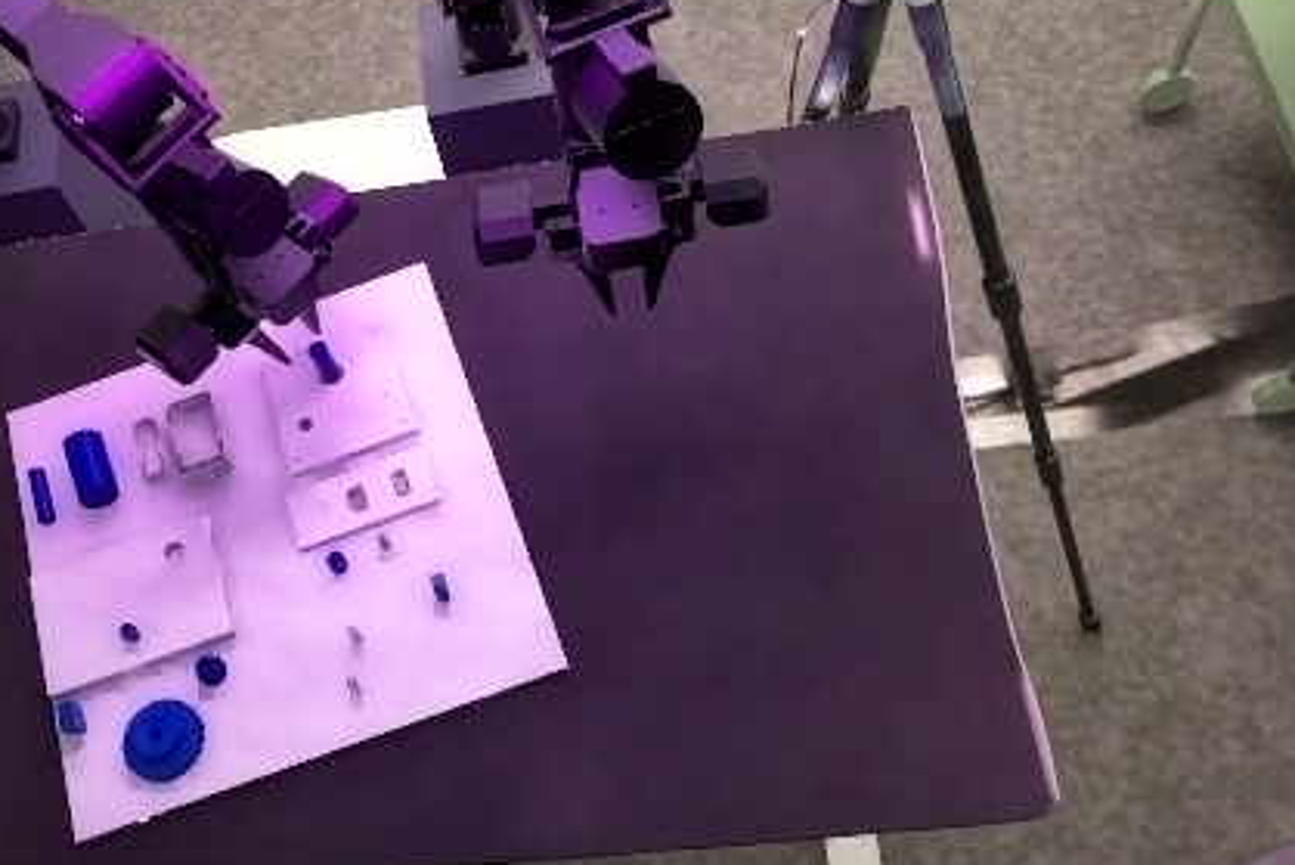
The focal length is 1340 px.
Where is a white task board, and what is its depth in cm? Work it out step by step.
Location: (190, 463)
Opposite edges: (37, 630), (495, 466)
Span in pixels = √((495 - 37)² + (630 - 466)²) = 486 px
Physical span ≈ 38.0 cm
Distance = focal length × physical span / span in pixels = 1340 × 38.0 / 486 = 104.8 cm
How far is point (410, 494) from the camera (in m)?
1.045
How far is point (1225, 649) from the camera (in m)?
1.721
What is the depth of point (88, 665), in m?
1.024
